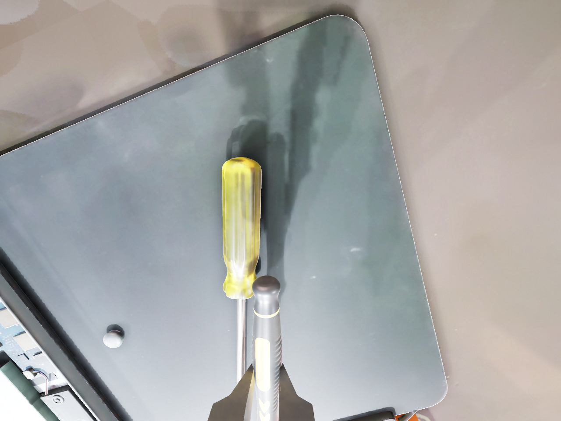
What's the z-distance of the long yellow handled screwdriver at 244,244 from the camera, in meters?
0.13 m

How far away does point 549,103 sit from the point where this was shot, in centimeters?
14 cm

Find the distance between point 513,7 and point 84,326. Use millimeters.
343 mm

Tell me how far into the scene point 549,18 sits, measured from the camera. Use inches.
5 in

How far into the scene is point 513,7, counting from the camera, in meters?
0.12 m

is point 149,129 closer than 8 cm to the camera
No

